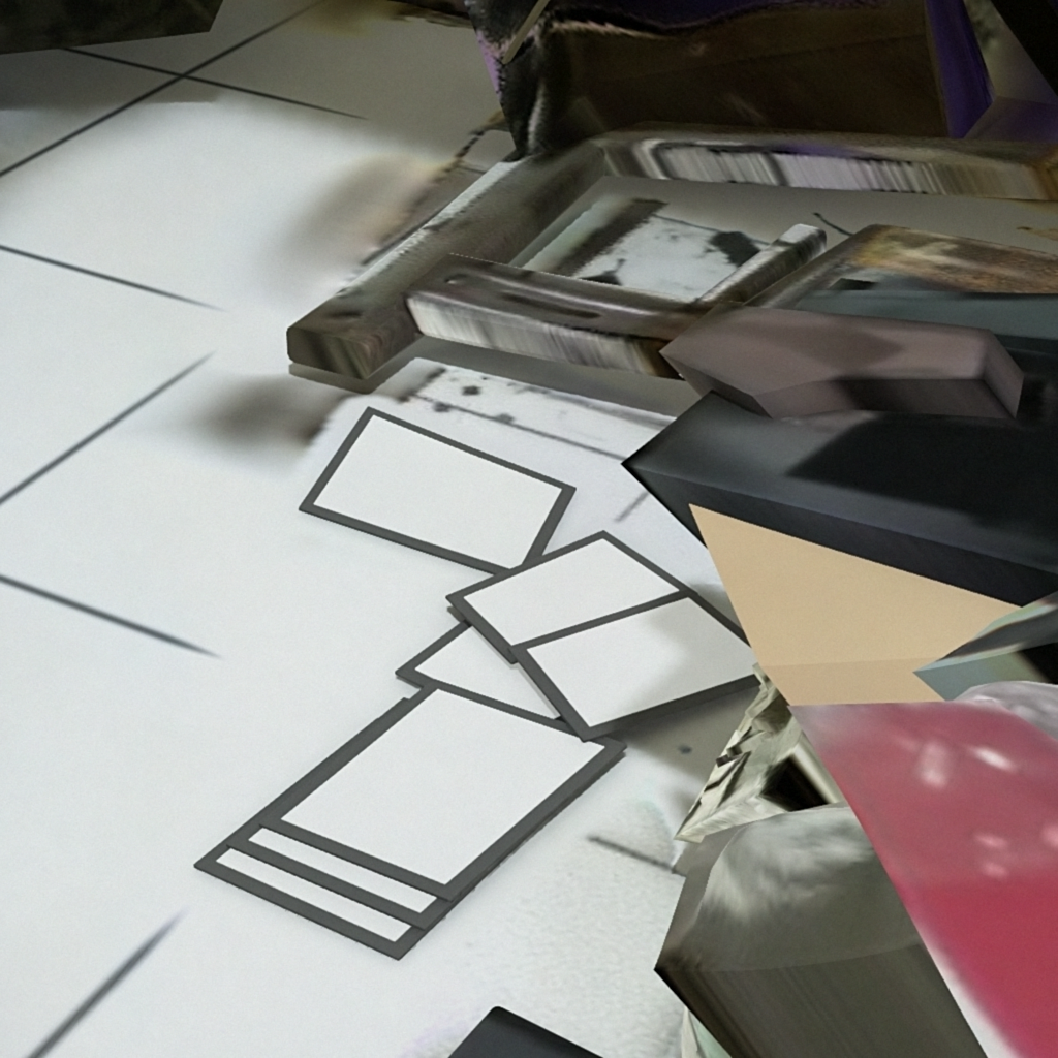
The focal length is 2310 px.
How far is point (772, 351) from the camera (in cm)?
97.2
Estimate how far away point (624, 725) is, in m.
1.111
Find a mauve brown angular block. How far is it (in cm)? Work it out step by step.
Pixel: (895, 353)
Edge pixels: (661, 353), (1021, 384)
Size in pixels = sqrt((1021 - 661)**2 + (384 - 353)**2) = 361 px
Real size ~ 15.2 cm
Depth = focal length * real size / size in pixels = 2310 * 15.2 / 361 = 97.3 cm
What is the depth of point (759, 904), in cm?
74.0
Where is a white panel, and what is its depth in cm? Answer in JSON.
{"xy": [403, 815], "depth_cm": 105.6}
